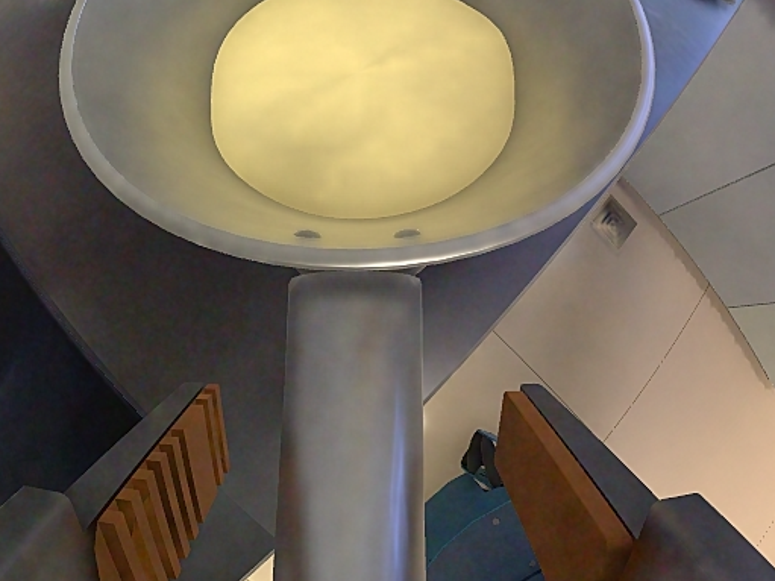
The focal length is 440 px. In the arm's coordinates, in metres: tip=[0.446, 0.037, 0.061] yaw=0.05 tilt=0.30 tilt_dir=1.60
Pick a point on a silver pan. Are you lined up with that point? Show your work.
Silver pan: at (291, 50)
Going straight down, the gripper lands at: (362, 414)
Error right in the image ≈ -0.027 m
Error up in the image ≈ 0.133 m
Image right, in the arm's axes = (cos(yaw), sin(yaw)) = (cos(0.05), sin(0.05)) = (0.999, 0.050)
Image up, in the arm's axes = (-sin(yaw), cos(yaw)) = (-0.050, 0.999)
Move = error right · image right + error up · image up = -0.027 · (0.999, 0.050) + 0.133 · (-0.050, 0.999) = (-0.034, 0.132) m
New position = tip + move = (0.446, 0.037) + (-0.034, 0.132) = (0.412, 0.169) m
Length of the move = √((-0.034)² + 0.132²) = 0.136 m
Lined up (within 0.02 m)? 0.136 ≥ 0.02, so no
